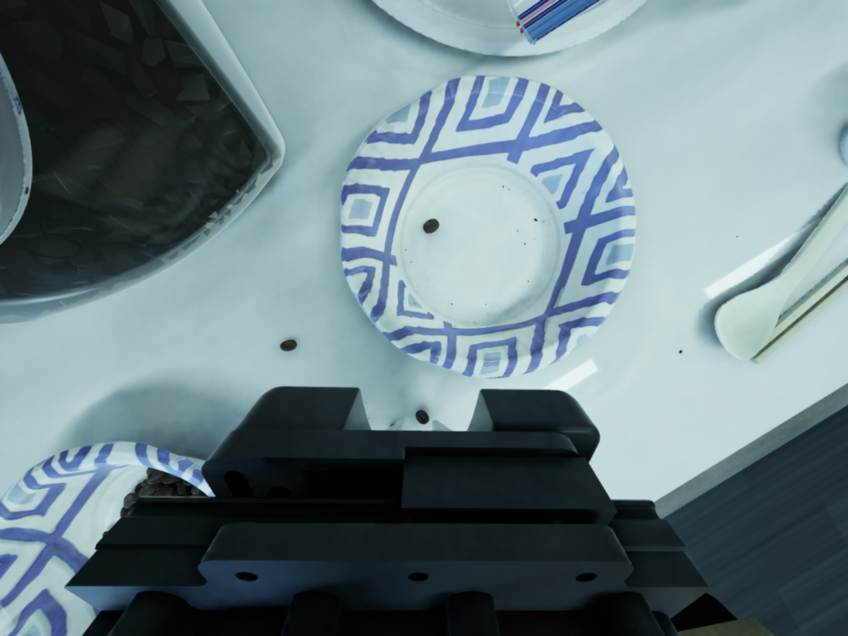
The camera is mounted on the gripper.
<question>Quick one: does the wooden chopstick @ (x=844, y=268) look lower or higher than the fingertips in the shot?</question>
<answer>higher</answer>
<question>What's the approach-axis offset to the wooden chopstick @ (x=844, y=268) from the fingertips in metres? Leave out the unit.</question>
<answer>0.053</answer>
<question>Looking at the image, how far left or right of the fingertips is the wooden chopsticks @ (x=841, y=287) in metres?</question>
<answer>right: 0.279</answer>
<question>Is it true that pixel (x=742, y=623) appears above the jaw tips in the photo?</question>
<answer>no</answer>
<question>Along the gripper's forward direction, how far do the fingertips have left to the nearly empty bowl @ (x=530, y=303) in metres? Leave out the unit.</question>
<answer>0.036</answer>
